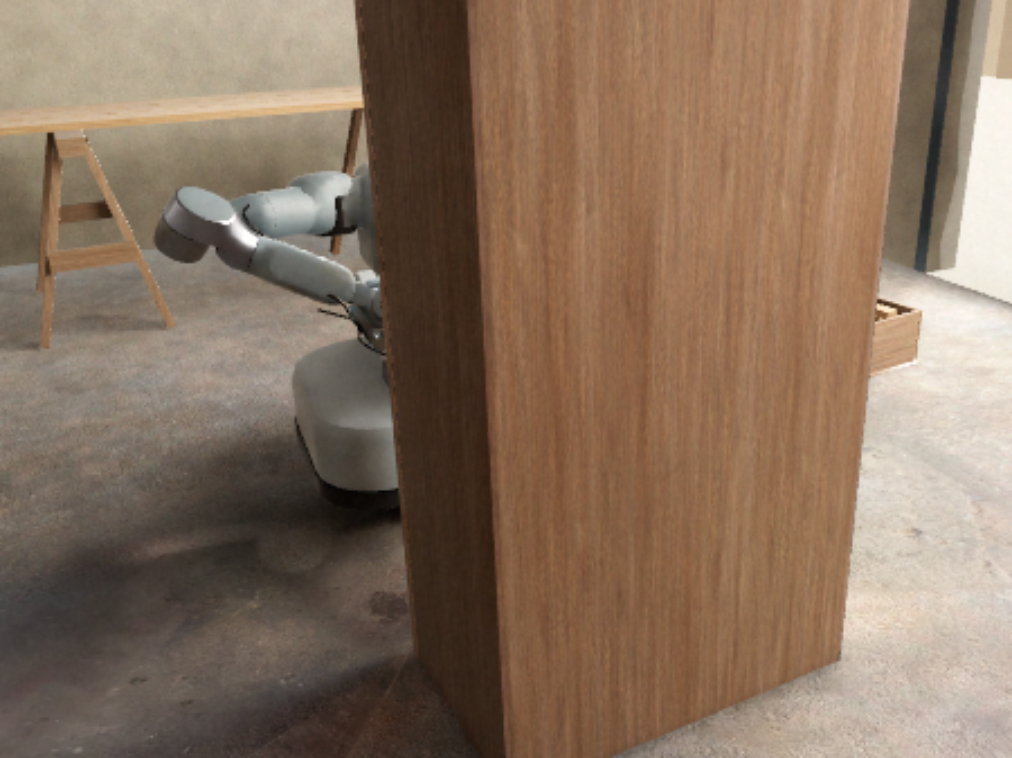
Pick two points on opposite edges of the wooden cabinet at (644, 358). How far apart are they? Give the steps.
True span ≈ 74.5 cm
Edge pixels: (386, 358), (870, 358)
Span in the image = 870 − 386 = 484 px
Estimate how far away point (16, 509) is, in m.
2.308
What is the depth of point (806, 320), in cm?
141.6
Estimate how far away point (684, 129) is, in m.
1.213
